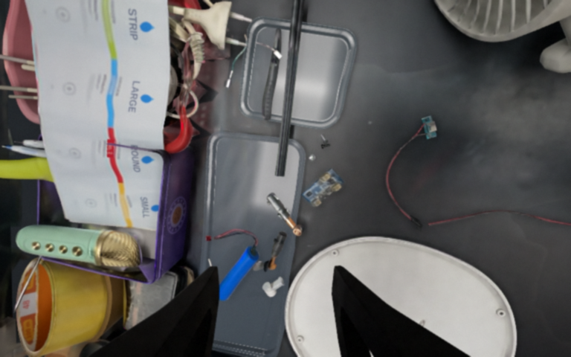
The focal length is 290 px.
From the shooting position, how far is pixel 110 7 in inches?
8.68

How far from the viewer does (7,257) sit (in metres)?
0.38

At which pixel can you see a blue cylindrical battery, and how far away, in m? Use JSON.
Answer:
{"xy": [238, 269], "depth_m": 0.304}

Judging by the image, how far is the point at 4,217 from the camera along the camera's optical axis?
0.37 meters

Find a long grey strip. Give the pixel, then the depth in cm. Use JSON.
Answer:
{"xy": [267, 117], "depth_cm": 27.2}

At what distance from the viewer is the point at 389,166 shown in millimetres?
275

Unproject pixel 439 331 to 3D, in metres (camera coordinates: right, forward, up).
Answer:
(0.156, 0.298, -0.155)

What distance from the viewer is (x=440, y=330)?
298 millimetres

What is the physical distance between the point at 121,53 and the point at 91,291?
24.1 centimetres

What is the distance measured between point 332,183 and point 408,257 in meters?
0.10

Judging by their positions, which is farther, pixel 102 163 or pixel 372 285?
pixel 372 285

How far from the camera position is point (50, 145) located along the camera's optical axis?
26.1cm

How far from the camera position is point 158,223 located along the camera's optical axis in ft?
0.87

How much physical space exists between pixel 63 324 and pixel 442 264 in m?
0.37

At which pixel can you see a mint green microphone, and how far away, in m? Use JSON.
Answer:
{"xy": [109, 244], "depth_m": 0.286}

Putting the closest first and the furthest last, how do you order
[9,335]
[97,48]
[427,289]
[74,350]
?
[97,48] < [427,289] < [74,350] < [9,335]

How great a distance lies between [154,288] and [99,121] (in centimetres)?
18.2

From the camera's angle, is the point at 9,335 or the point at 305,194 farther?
the point at 9,335

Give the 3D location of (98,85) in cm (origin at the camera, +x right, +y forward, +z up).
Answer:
(-15.4, 24.1, 7.6)

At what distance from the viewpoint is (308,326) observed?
1.058ft

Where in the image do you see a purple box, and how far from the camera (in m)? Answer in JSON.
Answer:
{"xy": [167, 234], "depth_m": 0.286}

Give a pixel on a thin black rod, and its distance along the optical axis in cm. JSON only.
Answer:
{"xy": [297, 10], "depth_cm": 25.2}
